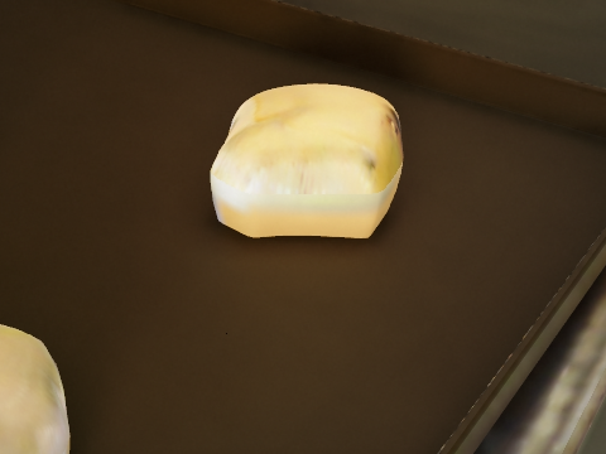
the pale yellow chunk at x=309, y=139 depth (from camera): 28 centimetres
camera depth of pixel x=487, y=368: 25 centimetres
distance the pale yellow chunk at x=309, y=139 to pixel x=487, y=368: 6 centimetres
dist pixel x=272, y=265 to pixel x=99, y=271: 4 centimetres
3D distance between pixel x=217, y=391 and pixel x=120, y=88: 13 centimetres
